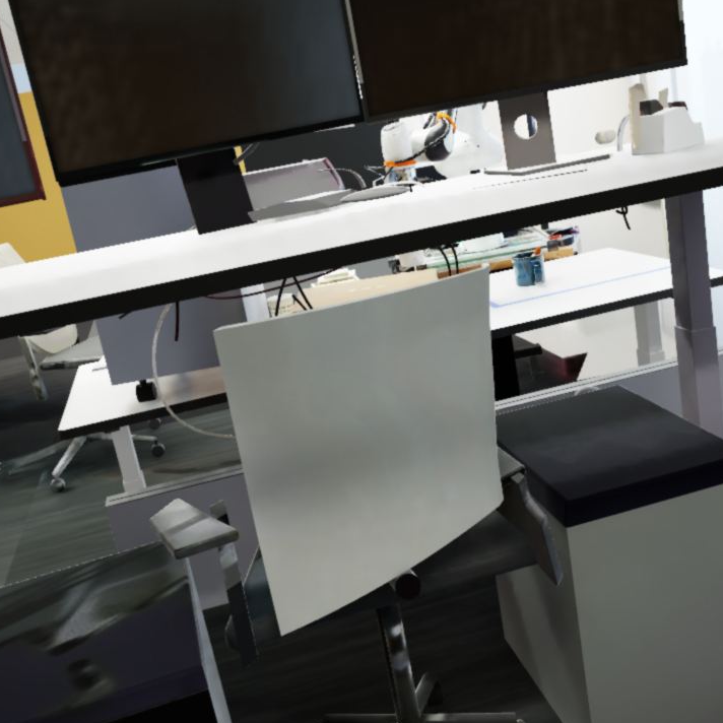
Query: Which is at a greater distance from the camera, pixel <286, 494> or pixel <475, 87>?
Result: Pixel <475, 87>
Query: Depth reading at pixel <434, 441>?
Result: 150 cm
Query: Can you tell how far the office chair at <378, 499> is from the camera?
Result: 153 cm
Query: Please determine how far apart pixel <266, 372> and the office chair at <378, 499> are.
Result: 32 cm
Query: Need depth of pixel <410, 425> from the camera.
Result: 146 cm
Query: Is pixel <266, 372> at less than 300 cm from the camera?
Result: Yes
